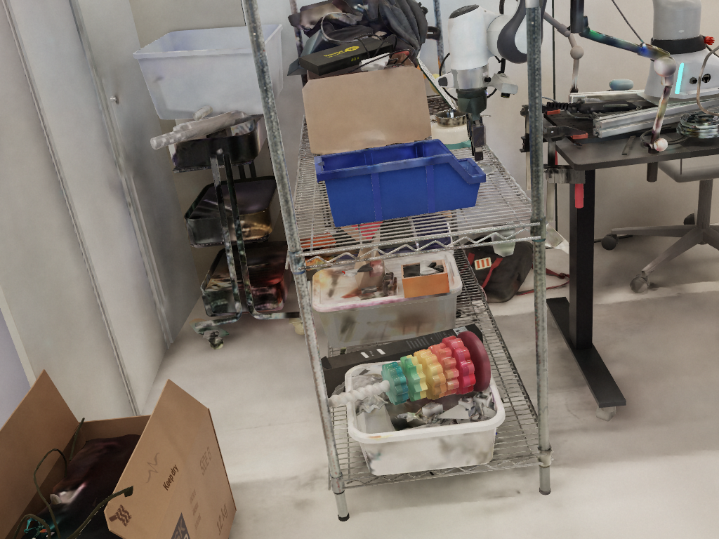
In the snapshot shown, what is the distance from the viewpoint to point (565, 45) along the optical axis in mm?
2712

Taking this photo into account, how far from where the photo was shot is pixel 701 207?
8.658ft

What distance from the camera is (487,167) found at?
183.5 cm

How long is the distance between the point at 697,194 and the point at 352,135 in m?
1.651

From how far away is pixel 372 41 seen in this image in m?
2.277

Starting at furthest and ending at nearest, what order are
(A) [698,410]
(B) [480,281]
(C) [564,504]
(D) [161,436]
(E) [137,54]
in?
(B) [480,281]
(E) [137,54]
(A) [698,410]
(C) [564,504]
(D) [161,436]

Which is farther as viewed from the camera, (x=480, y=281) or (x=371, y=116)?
(x=480, y=281)

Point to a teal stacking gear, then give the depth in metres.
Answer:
(397,382), 1.675 metres

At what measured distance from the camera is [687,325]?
7.744ft

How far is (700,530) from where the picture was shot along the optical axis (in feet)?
5.275

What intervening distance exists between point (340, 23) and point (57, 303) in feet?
4.363

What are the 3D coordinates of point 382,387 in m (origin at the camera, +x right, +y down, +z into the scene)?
(0.054, 0.278, 1.700)

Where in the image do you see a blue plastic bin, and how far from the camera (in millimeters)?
[352,190], 1543 millimeters

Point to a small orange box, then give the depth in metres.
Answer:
(412, 288), 2.117 metres

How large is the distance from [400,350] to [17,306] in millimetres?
962

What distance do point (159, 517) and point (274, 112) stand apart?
804 millimetres

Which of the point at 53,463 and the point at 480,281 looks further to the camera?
the point at 480,281

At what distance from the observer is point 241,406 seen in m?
2.275

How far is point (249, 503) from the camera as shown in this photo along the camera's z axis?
1.874 meters

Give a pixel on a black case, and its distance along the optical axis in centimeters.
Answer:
(322, 58), 219.0 centimeters

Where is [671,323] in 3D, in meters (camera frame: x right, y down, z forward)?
(1.032, 0.178, 2.388)
